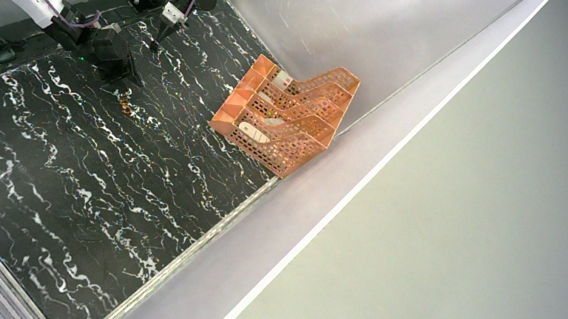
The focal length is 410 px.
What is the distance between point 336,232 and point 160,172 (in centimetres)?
139.5

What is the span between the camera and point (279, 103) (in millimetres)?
1566

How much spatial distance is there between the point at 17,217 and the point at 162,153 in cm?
41.1

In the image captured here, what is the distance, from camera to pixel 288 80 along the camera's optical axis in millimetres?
1472

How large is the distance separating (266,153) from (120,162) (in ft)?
1.48

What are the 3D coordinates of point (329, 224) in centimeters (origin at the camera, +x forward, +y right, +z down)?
(239.5, 26.4, 37.6)

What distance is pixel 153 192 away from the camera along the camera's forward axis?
1.21 meters

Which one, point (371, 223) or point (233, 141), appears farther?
point (371, 223)

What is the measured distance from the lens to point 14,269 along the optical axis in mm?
980

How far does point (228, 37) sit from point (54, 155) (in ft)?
2.51

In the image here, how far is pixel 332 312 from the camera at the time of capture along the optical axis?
2.18 m

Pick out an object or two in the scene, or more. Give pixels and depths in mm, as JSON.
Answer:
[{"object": "orange divided organizer box", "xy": [325, 123], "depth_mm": 1260}]

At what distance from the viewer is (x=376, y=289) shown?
237.4 centimetres

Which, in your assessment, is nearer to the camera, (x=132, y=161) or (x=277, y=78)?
(x=132, y=161)

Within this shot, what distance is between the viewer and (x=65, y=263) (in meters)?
1.03

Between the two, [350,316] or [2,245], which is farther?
[350,316]

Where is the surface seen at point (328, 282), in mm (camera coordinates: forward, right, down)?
(2243, 243, 670)

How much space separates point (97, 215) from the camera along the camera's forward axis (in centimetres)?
111.1
